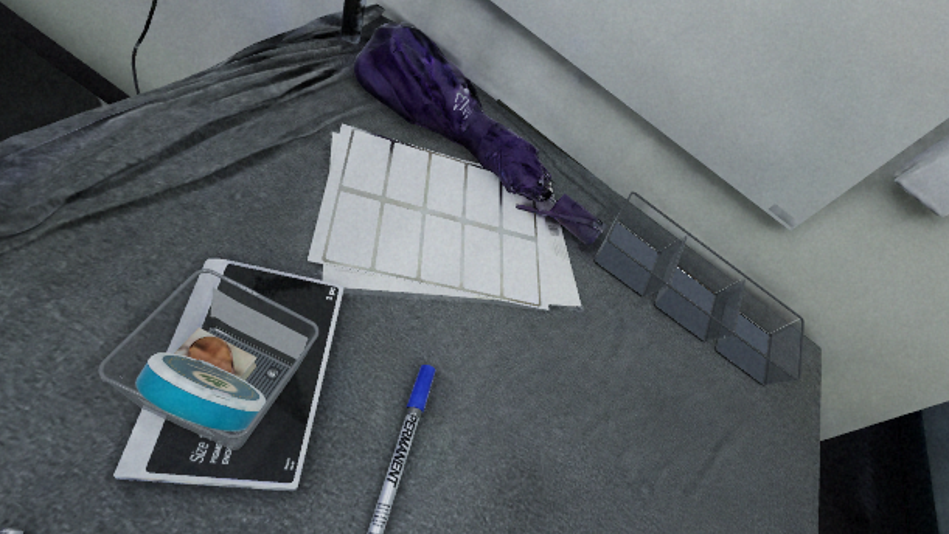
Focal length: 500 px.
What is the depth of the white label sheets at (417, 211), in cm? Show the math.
Real size: about 28.2 cm
Opposite edges: (324, 192), (546, 237)
Size in the image = sqrt((546 - 324)^2 + (237 - 192)^2) = 227 px
Distance from the camera = focal length * real size / size in the image = 500 * 28.2 / 227 = 62.1 cm
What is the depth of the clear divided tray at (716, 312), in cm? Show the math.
Real size: about 33.3 cm
Opposite edges: (612, 225), (801, 364)
Size in the image = sqrt((801 - 612)^2 + (364 - 225)^2) = 235 px
Distance from the camera = focal length * real size / size in the image = 500 * 33.3 / 235 = 70.9 cm
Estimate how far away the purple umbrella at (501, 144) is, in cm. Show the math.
Real size: about 39.8 cm
Opposite edges: (368, 41), (607, 226)
Size in the image = sqrt((607 - 368)^2 + (226 - 41)^2) = 302 px
Distance from the camera = focal length * real size / size in the image = 500 * 39.8 / 302 = 65.9 cm
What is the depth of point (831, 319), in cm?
79.4
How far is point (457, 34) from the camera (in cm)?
75.5
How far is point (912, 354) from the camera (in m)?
0.773
